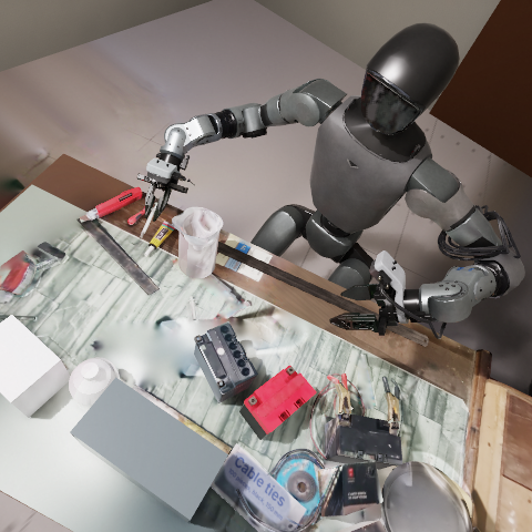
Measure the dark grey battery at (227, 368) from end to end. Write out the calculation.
Actual size ~ 13.1 cm
Edges: (208, 330), (239, 392)
Apparent size = sqrt((239 - 208)**2 + (392 - 330)**2) = 69 px
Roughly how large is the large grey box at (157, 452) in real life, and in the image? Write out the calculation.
Actual size ~ 21.7 cm
Edges: (92, 404), (208, 489)
Apparent size = sqrt((208 - 92)**2 + (489 - 404)**2) = 144 px
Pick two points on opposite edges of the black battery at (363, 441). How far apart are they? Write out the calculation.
Actual size ~ 13.5 cm
Edges: (325, 435), (401, 447)
Apparent size = sqrt((401 - 325)**2 + (447 - 435)**2) = 77 px
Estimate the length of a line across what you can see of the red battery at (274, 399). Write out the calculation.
Actual size ~ 6.8 cm
Edges: (262, 385), (288, 416)
Apparent size = sqrt((288 - 262)**2 + (416 - 385)**2) = 40 px
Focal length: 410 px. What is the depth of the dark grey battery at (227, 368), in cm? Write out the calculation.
Distance from the camera = focal length * actual size / apparent size = 410 * 13.1 / 69 = 77.8 cm
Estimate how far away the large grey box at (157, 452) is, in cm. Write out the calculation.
Distance from the camera = focal length * actual size / apparent size = 410 * 21.7 / 144 = 61.8 cm
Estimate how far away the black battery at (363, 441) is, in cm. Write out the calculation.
Distance from the camera = focal length * actual size / apparent size = 410 * 13.5 / 77 = 71.9 cm
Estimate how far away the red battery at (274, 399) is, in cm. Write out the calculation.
Distance from the camera = focal length * actual size / apparent size = 410 * 6.8 / 40 = 69.7 cm
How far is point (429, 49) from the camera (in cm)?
55.8
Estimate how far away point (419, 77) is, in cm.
56.1
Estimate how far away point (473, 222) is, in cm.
71.9
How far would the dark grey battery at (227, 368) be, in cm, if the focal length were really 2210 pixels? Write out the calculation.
Distance from the camera = focal length * actual size / apparent size = 2210 * 13.1 / 69 = 419.6 cm
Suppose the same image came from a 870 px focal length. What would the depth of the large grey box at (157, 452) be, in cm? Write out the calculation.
Distance from the camera = focal length * actual size / apparent size = 870 * 21.7 / 144 = 131.1 cm
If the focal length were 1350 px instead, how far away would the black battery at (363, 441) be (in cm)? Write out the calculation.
Distance from the camera = focal length * actual size / apparent size = 1350 * 13.5 / 77 = 236.7 cm
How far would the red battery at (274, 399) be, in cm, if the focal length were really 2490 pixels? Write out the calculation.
Distance from the camera = focal length * actual size / apparent size = 2490 * 6.8 / 40 = 423.3 cm
